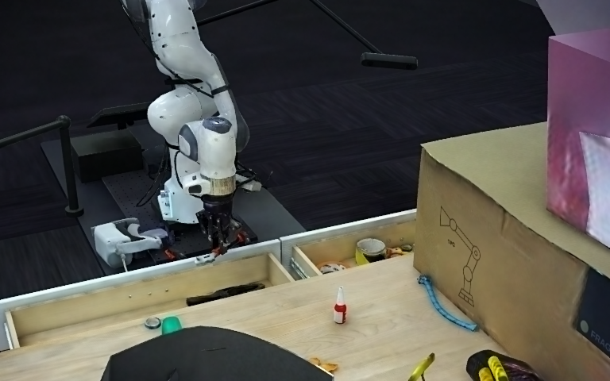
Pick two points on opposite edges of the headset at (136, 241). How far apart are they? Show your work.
Real size: about 19.8 cm
Edge pixels: (97, 252), (167, 233)
Size in pixels = sqrt((167 - 97)^2 + (252 - 233)^2) = 73 px
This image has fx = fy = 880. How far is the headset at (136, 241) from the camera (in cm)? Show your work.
Distance = focal length * real size / size in pixels = 880 * 19.8 / 73 = 238.7 cm
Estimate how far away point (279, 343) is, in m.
1.903
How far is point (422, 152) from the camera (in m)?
2.046
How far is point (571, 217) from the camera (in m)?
1.684
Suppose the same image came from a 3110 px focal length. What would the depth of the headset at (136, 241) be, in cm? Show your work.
Distance = focal length * real size / size in pixels = 3110 * 19.8 / 73 = 843.5 cm
